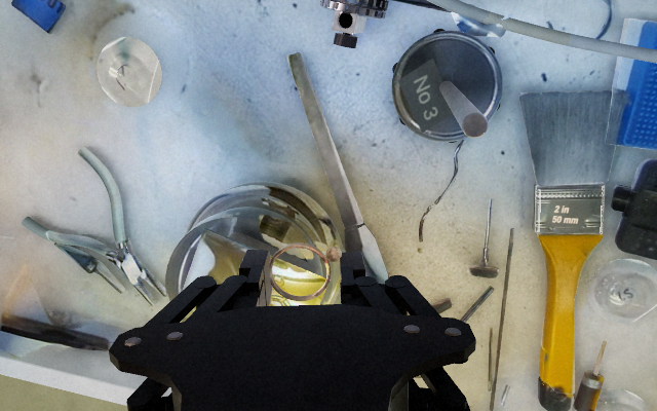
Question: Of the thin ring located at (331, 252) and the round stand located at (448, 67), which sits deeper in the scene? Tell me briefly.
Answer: The round stand, by depth.

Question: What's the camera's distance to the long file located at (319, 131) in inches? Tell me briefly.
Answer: 16.2 in, roughly.

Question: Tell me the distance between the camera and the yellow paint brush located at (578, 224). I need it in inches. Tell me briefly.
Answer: 15.5 in.

